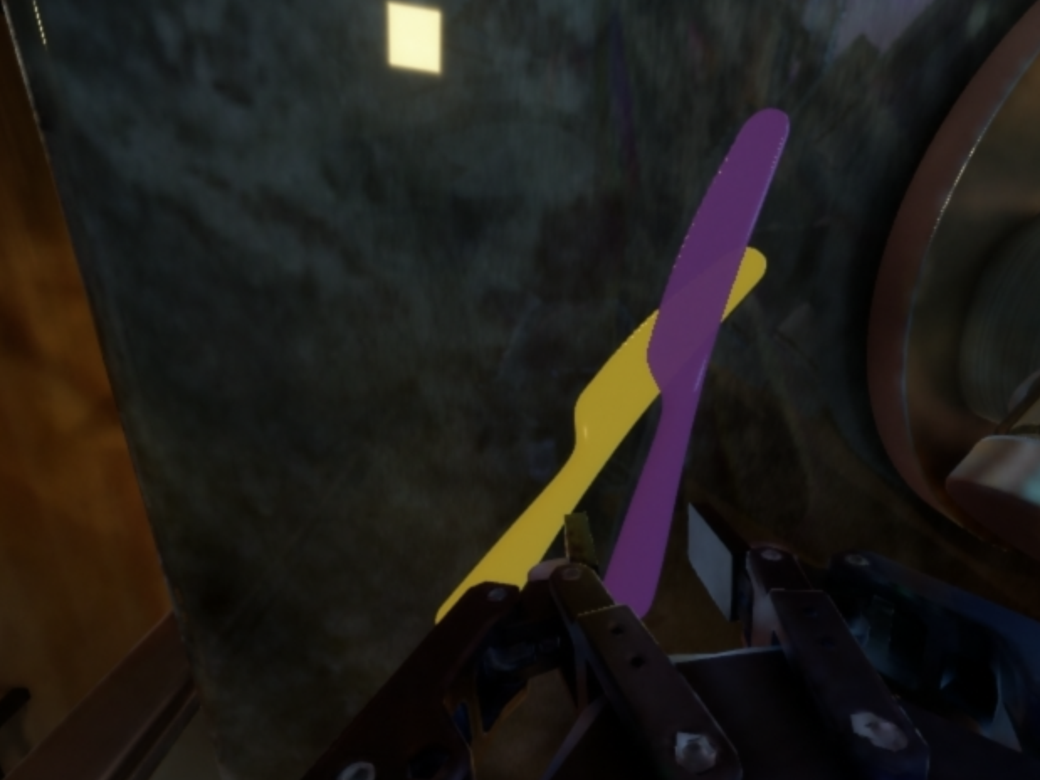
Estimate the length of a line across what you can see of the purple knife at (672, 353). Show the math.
True size ≈ 1.9 cm
Endpoints: (648, 346), (706, 363)
Apparent size = sqrt((706 - 648)^2 + (363 - 346)^2) = 60 px
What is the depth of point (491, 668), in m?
0.115
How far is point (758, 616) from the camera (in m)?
0.113
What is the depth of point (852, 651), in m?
0.084
